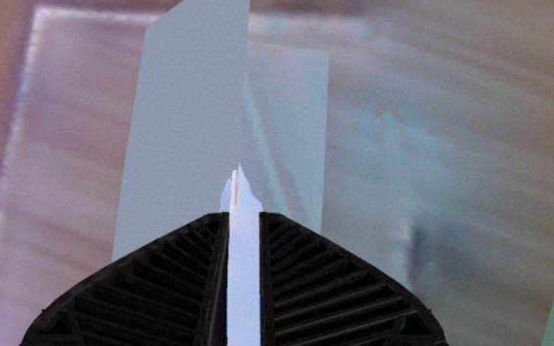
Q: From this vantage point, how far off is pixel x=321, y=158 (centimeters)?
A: 15.9 centimeters from the camera.
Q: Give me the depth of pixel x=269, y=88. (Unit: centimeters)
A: Maybe 16.2 centimeters.
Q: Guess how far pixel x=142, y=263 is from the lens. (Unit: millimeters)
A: Depth: 77 millimeters.
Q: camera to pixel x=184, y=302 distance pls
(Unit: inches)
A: I'd estimate 2.7 inches.
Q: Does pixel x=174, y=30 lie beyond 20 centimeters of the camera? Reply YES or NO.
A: NO.
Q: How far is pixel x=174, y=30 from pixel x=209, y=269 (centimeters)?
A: Just about 9.7 centimeters.
